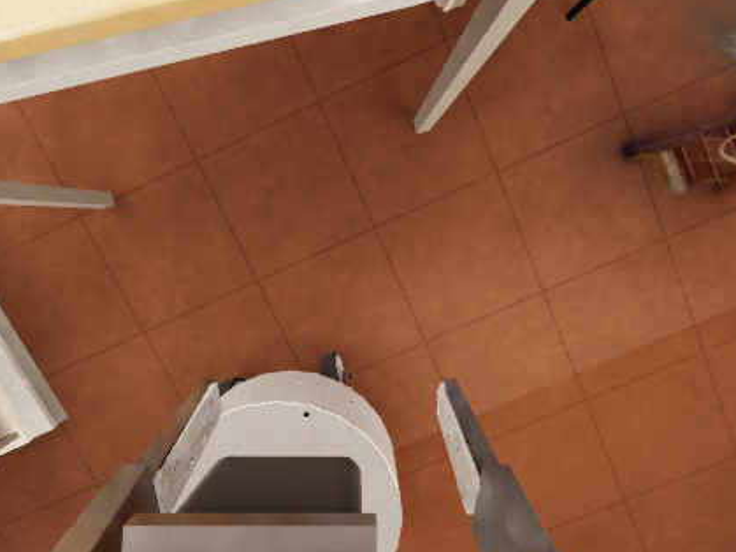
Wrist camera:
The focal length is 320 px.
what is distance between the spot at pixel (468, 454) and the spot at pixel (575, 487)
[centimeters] 142.3 cm
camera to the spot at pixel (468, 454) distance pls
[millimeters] 100 mm
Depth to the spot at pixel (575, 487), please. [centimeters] 116.9 cm
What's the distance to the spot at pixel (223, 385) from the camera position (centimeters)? 92.6 cm
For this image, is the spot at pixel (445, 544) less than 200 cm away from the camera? Yes
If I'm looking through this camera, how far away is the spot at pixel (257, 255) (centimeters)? 98.7 cm
